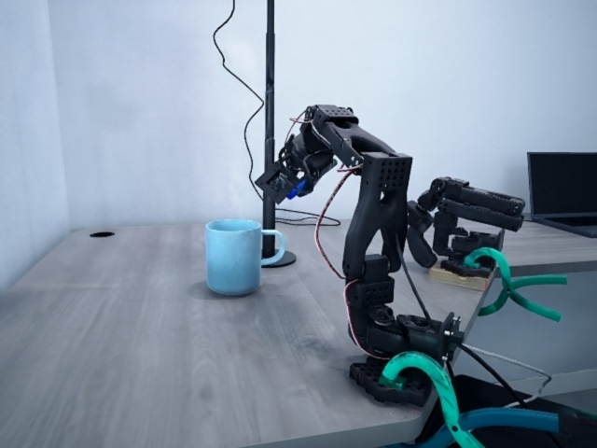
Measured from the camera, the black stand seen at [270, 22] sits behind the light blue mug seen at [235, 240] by 0.12 m.
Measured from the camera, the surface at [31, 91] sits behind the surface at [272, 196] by 0.31 m.
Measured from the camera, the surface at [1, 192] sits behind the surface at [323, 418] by 0.33 m.
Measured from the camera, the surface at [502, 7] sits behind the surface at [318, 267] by 0.45 m.
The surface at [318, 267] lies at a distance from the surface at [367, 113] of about 0.62 m.
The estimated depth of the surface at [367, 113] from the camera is 1.29 m.
